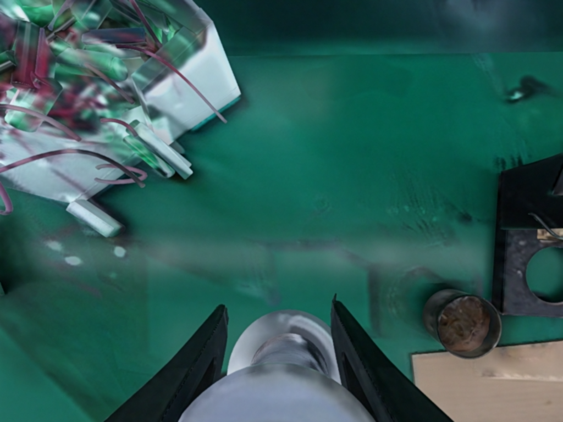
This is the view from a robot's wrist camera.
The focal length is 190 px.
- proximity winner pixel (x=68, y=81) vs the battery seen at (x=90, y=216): Pixel (x=68, y=81).
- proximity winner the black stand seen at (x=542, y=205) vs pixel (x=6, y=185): The black stand seen at (x=542, y=205).
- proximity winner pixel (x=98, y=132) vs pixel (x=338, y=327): Pixel (x=338, y=327).
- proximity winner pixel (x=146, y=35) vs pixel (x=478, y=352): Pixel (x=146, y=35).
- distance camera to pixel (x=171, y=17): 16.6 cm.
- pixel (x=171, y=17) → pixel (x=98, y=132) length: 14.0 cm.
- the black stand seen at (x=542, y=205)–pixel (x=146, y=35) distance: 38.6 cm.
